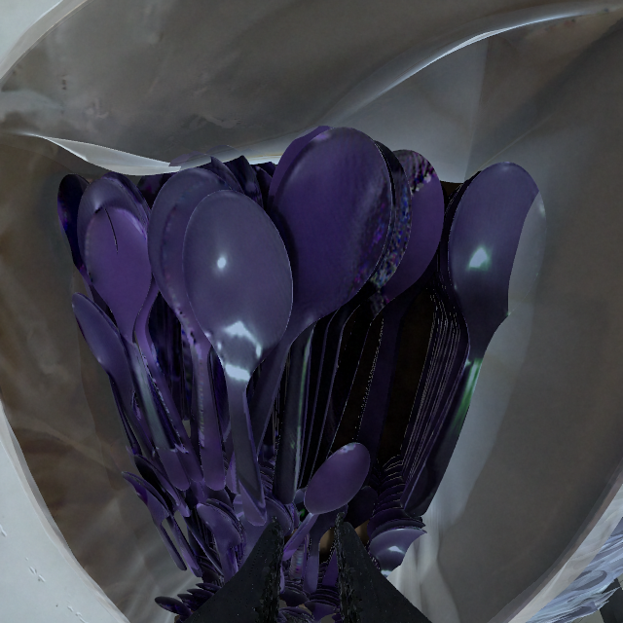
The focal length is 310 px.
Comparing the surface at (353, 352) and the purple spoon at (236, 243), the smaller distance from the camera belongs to the purple spoon at (236, 243).
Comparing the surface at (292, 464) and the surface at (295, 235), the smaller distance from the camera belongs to the surface at (295, 235).
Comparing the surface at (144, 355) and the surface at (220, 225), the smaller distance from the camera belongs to the surface at (220, 225).
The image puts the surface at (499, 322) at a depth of 9cm.
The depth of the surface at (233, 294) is 9cm.
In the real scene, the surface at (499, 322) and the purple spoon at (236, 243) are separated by 8cm, point to point.
